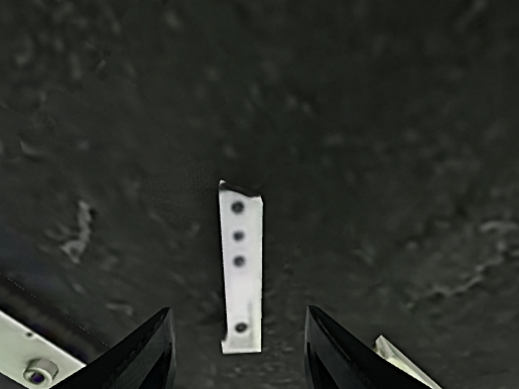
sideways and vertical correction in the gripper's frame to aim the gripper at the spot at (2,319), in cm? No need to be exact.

Aligning the claw with the spot at (2,319) in gripper coordinates takes 11 centimetres to the left and 2 centimetres down.

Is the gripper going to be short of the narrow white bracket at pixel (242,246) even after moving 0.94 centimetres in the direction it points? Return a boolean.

True

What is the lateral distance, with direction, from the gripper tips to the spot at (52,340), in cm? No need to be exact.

My estimate is 9 centimetres to the left.

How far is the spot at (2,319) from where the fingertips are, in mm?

The fingertips are 116 millimetres from the spot at (2,319).

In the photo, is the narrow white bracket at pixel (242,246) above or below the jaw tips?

The narrow white bracket at pixel (242,246) appears above the jaw tips in the photo.

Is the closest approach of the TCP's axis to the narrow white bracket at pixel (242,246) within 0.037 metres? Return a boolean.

True

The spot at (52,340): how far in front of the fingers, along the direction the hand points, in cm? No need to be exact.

About 2 centimetres, forward only.

